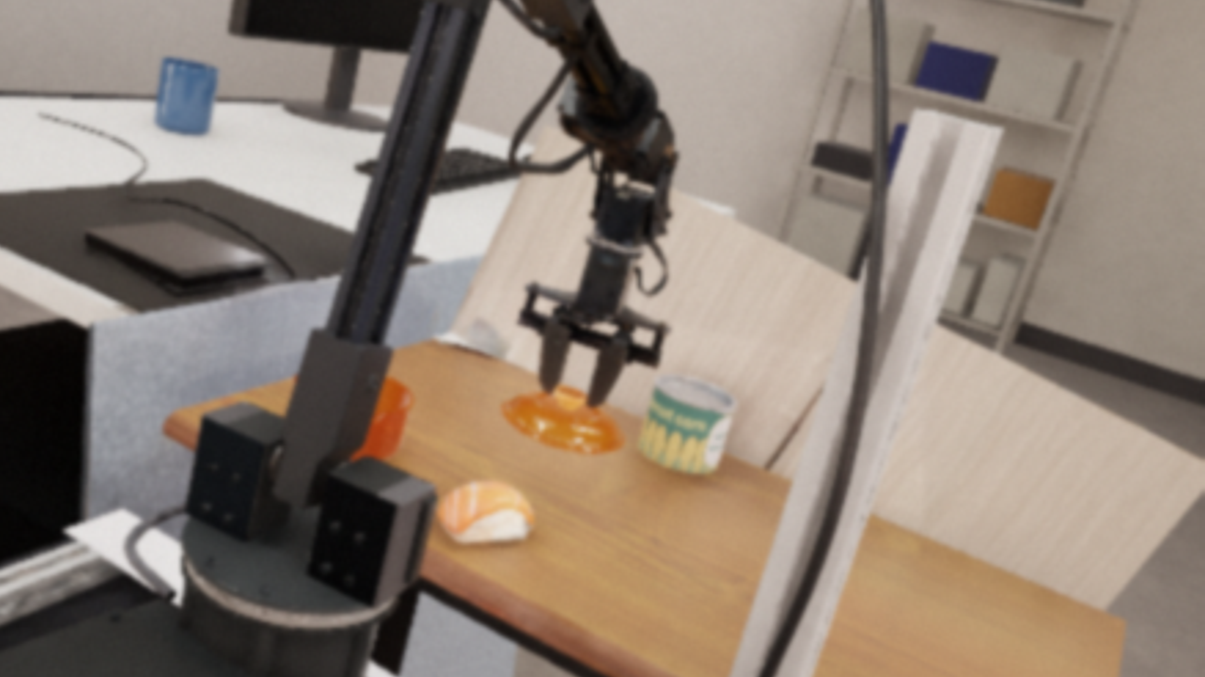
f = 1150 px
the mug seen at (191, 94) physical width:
7.8 centimeters
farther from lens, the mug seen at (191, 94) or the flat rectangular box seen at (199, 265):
the mug
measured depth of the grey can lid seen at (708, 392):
93.1 centimeters
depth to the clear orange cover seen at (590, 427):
76.0 centimeters
